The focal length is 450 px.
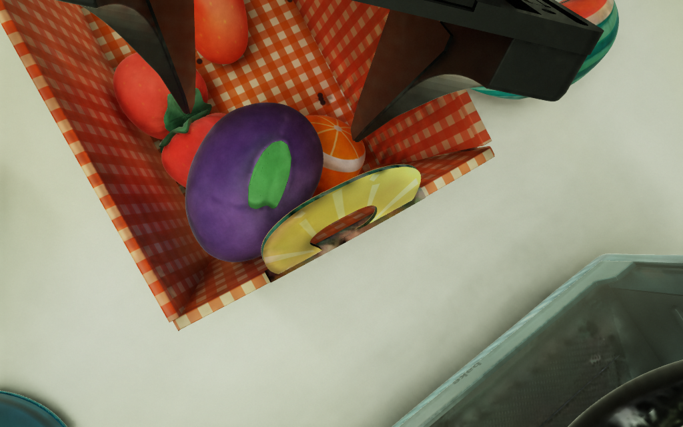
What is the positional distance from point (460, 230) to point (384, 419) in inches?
5.66

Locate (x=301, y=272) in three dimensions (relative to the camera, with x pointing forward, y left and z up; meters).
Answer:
(0.308, 0.028, -0.040)

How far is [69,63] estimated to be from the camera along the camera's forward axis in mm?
224

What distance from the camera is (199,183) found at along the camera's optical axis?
0.207 metres

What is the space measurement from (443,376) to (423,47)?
0.826 feet

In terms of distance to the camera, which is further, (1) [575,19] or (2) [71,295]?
(2) [71,295]

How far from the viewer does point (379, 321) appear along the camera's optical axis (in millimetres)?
316

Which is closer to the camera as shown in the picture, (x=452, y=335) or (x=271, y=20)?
(x=271, y=20)

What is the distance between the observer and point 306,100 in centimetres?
30.5

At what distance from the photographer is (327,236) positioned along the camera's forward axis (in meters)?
0.216

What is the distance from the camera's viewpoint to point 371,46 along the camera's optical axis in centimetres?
26.5

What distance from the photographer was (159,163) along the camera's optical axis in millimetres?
273

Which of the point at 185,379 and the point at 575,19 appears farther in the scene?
the point at 185,379

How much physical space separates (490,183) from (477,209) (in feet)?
0.074

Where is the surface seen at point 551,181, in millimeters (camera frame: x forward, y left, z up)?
(348, -163, 25)

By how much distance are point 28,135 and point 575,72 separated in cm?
30.8

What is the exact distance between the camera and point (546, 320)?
0.274 meters
